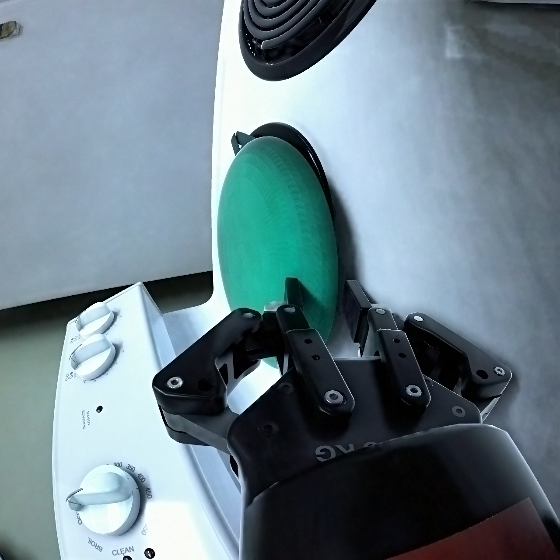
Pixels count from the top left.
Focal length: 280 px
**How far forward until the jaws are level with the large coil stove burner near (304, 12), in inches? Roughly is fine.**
About 2 inches.

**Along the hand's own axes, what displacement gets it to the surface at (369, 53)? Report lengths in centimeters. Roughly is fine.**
3 centimeters to the right, 15 centimeters up, 1 centimeter forward.

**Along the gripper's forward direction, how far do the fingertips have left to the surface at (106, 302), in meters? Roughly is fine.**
About 0.15 meters.

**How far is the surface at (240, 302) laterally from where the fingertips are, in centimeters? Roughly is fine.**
6 centimeters to the left.

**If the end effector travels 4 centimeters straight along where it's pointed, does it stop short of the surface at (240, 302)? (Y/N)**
Y.

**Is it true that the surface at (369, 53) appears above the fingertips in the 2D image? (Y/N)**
Y.

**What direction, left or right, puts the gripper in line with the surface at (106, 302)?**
Left.

